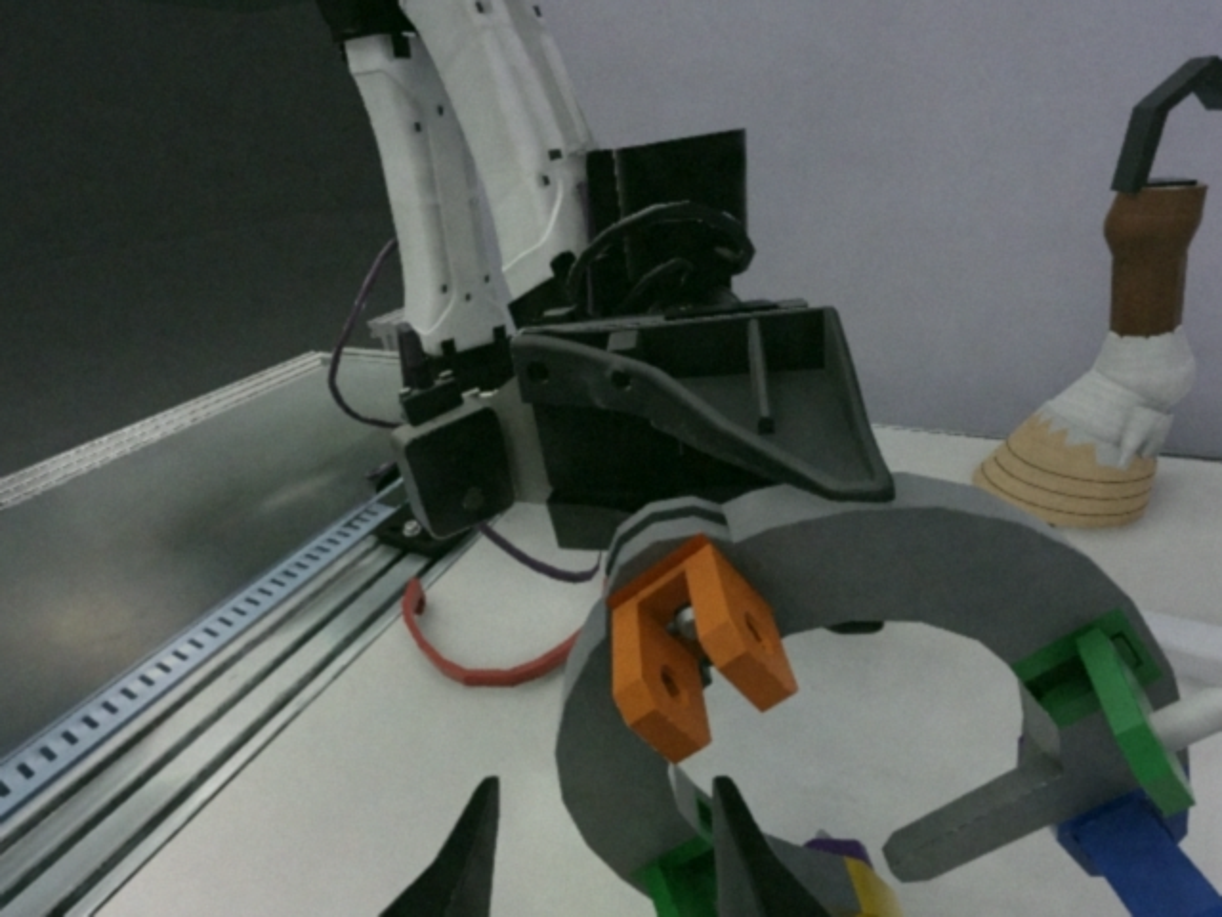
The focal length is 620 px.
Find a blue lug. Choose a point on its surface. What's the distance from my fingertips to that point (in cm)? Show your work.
Where the fingertips would meet: at (600, 835), depth ≈ 13.9 cm
Blue lug: at (1148, 866), depth ≈ 14.5 cm
Ahead = object depth - fingertip depth = 14.5 - 13.9 = 0.6 cm
Right of the fingertips ≈ 12.9 cm
Down from the fingertips ≈ 1.1 cm
Distance = √(ahead² + right² + down²) = √(0.6² + 12.9² + 1.1²) = 13.0 cm
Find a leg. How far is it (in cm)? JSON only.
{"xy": [1056, 465], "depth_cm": 46.2}
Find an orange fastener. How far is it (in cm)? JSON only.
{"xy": [753, 654], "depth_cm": 10.1}
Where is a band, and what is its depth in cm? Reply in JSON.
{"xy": [411, 598], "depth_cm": 41.3}
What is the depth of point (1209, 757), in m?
0.298
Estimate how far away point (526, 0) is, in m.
0.317
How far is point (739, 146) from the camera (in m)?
0.250
